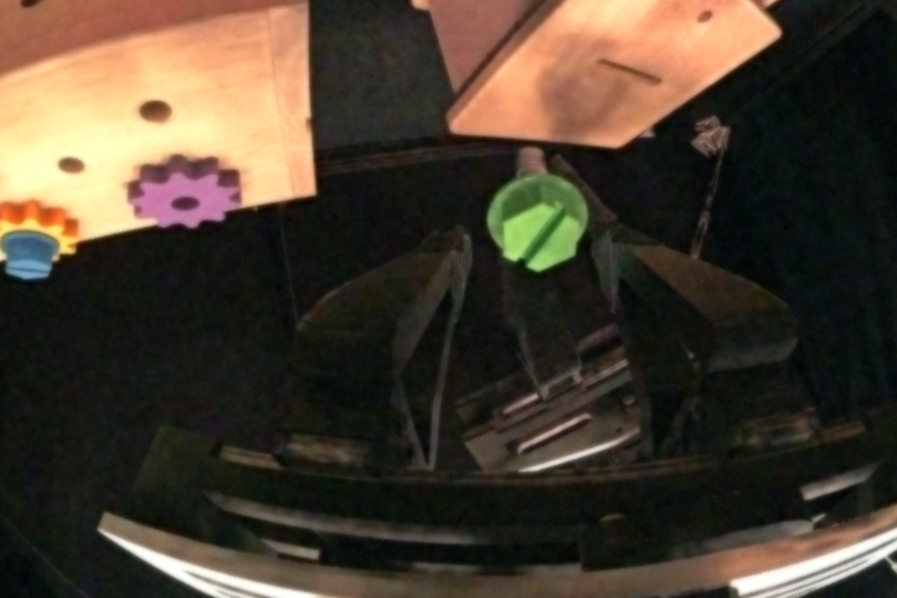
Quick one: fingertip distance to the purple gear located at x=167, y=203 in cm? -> 15.1 centimetres
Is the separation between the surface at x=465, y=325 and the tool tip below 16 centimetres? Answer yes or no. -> No
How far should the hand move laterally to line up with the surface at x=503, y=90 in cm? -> Left by 1.0 centimetres
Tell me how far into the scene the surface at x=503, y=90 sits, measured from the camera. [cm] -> 21.1 centimetres
